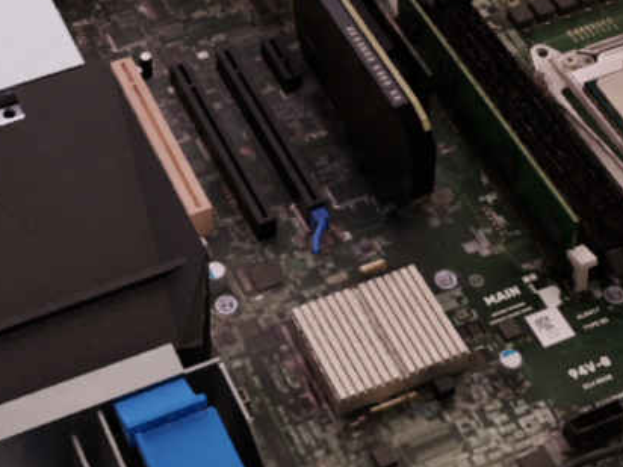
Query: Compute the depth of the graphics card seen at [386, 108] in camera coordinates. Use mm.
Result: around 492 mm
Query: Could you estimate how far the spot at pixel [236, 466] is from the camera (mm)?
Result: around 314 mm
Query: How far back from the lens is the memory module seen at [433, 47] (mm)?
Result: around 564 mm
Query: Is the spot at pixel [136, 32] more distant from the camera than 400 mm? Return a boolean.
Result: true
